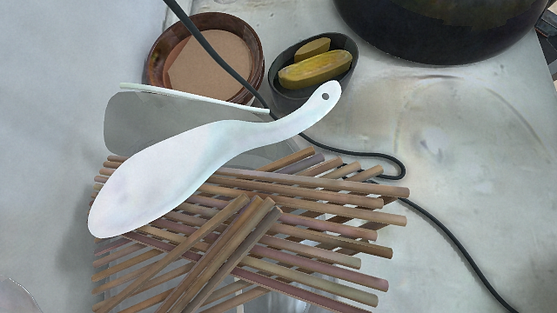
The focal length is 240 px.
Please tell me the depth of the spot at (373,199) as seen from the camera. Answer in cm. -> 17.7cm
What's the distance from my viewpoint to the wooden rod at pixel (289,260)? Answer in cm. -> 17.5cm
Depth estimate for the white spoon at pixel (144,175), please. Answer in cm. -> 19.5cm
Find the real distance, not the image one, between the wooden rod at pixel (289,260) and the white spoon at pixel (144,175). Answer in cm. -> 13.5cm
If I'm looking through this camera, how far away is the spot at (136,185)? Answer in cm. -> 19.1cm
The spot at (316,84) or the spot at (1,161), which one's closer? -> the spot at (1,161)
